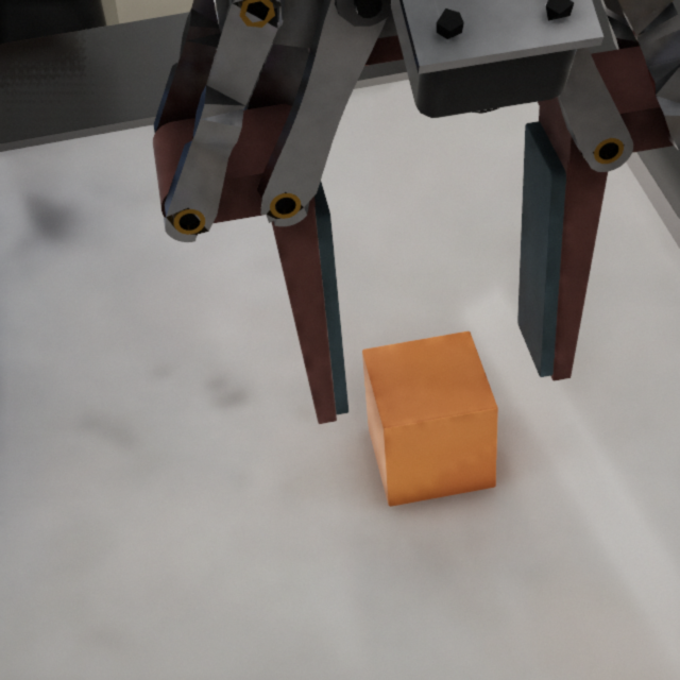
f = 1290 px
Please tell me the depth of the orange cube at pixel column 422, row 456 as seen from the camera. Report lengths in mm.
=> 309 mm or so.
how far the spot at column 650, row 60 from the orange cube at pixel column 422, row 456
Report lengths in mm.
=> Somewhere around 113 mm.
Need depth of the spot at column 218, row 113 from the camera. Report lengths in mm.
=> It's 229 mm away.
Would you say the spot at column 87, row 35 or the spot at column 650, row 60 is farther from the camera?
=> the spot at column 87, row 35
